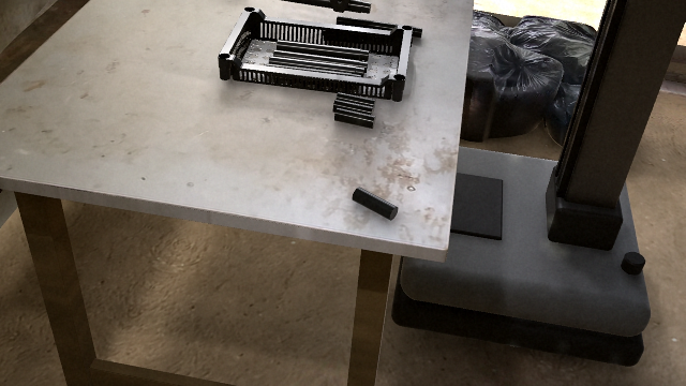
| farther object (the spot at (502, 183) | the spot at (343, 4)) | The spot at (502, 183). |
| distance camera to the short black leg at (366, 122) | 97.2 centimetres. |
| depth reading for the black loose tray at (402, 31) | 111.7 centimetres. |
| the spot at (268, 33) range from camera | 114.7 centimetres. |
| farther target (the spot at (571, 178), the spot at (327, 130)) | The spot at (571, 178). |
